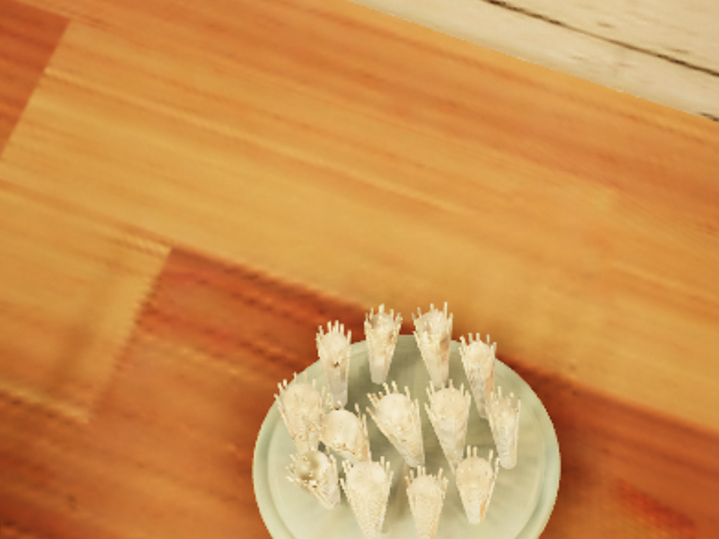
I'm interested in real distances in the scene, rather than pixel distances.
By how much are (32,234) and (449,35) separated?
7.2 cm

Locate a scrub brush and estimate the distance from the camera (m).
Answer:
(394, 497), 0.154 m

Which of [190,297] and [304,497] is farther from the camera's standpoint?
[190,297]

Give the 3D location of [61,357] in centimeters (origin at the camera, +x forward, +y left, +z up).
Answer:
(18.1, 4.4, -1.3)

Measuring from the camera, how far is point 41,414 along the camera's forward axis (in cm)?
17.9

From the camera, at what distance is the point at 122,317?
0.598 ft

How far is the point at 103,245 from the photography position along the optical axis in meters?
0.186

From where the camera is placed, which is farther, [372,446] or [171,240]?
[171,240]

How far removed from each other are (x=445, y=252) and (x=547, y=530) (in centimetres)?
4.4

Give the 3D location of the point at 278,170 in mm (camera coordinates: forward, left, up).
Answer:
(188, 12, 15)

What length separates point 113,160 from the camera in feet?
0.625

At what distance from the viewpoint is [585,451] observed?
170 millimetres

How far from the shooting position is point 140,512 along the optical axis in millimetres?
173

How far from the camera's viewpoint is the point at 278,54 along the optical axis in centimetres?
19.4

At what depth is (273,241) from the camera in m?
0.184

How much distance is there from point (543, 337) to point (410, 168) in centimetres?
3.4

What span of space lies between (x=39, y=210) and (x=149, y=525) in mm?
52
